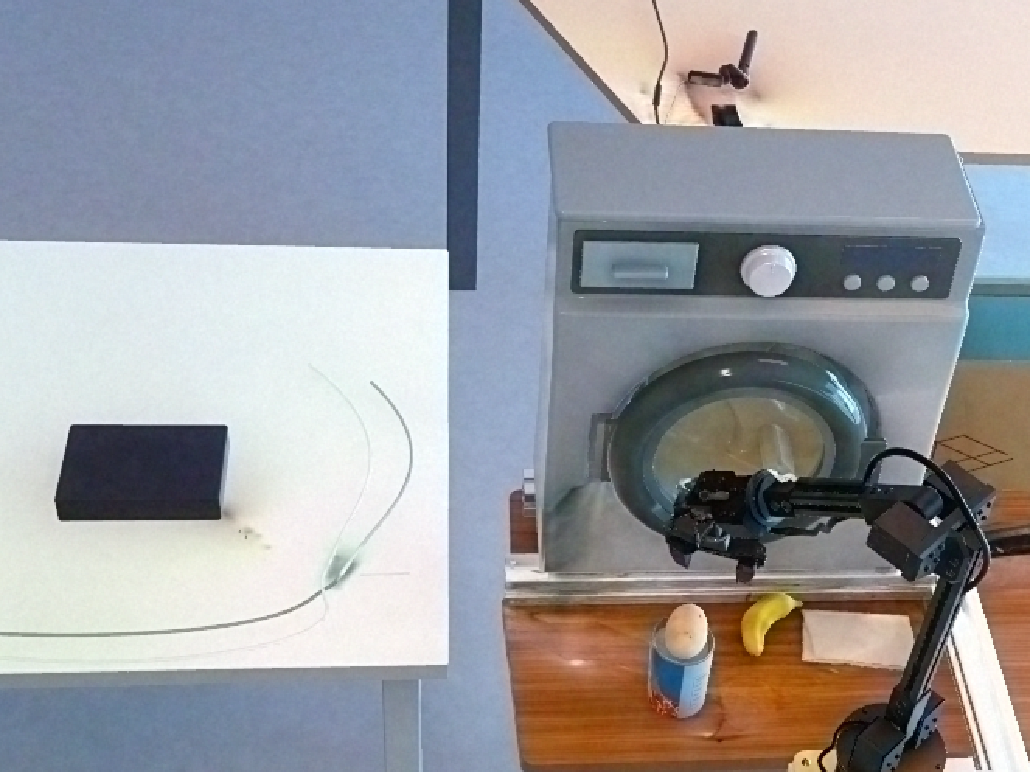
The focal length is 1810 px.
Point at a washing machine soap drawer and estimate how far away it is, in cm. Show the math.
Pixel: (623, 266)
Endpoints: (581, 263), (695, 265)
Size in pixels = √((695 - 581)² + (265 - 263)²) = 114 px
Physical size ≈ 10.2 cm
Distance from the camera = focal length × physical size / size in pixels = 1810 × 10.2 / 114 = 161.9 cm
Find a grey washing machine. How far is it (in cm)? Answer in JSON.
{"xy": [875, 205], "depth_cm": 162.6}
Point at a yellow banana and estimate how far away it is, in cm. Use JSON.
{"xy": [757, 620], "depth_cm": 185.9}
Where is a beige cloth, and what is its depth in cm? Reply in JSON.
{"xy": [873, 632], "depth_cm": 189.8}
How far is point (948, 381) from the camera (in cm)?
174.0
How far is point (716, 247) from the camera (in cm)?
160.8
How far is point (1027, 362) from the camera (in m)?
2.004
